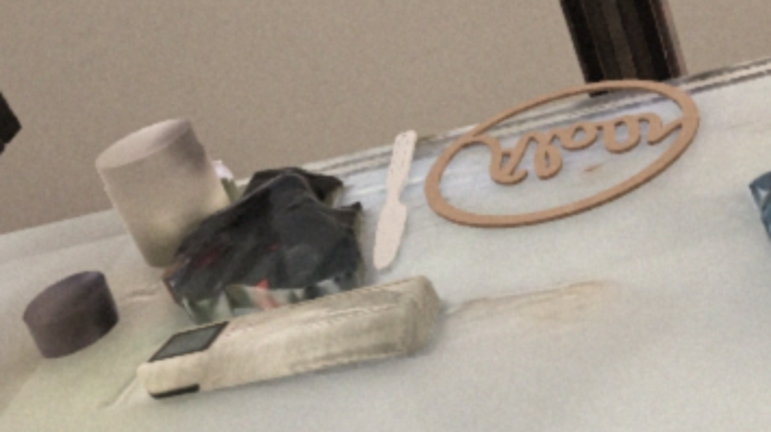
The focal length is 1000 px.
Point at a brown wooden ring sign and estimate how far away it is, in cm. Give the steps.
Position in the image: (652, 135)
Opposite edges: (425, 199), (696, 109)
Span in pixels = sqrt((696 - 425)**2 + (199 - 109)**2) = 286 px
Physical span ~ 18.3 cm
Depth = focal length * physical span / span in pixels = 1000 * 18.3 / 286 = 64.0 cm
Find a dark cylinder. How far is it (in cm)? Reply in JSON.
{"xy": [61, 333], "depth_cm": 61.3}
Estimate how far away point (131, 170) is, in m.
0.655
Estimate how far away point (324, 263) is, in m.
0.577
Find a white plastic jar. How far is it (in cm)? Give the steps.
Position in the image: (181, 209)
Opposite edges: (128, 231), (221, 184)
Span in pixels = sqrt((221 - 128)**2 + (231 - 184)**2) = 104 px
Physical span ~ 6.8 cm
Depth = focal length * physical span / span in pixels = 1000 * 6.8 / 104 = 65.4 cm
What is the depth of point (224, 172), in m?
0.740
